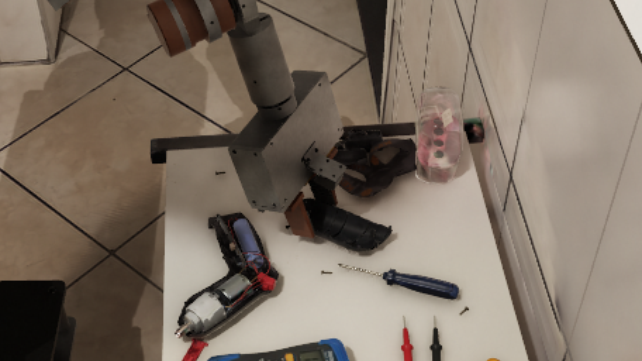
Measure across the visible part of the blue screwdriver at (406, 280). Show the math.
Real size ≈ 13.7 cm
Opposite edges: (338, 263), (458, 293)
Size in the image = √((458 − 338)² + (293 − 263)²) = 124 px
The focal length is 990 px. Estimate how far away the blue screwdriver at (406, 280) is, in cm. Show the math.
Distance = focal length × real size ÷ size in the image = 990 × 13.7 ÷ 124 = 109.4 cm
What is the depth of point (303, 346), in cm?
101.6
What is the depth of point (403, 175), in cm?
122.4
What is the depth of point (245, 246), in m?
1.121
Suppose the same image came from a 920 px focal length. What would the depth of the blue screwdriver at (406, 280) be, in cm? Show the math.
Distance = focal length × real size ÷ size in the image = 920 × 13.7 ÷ 124 = 101.6 cm
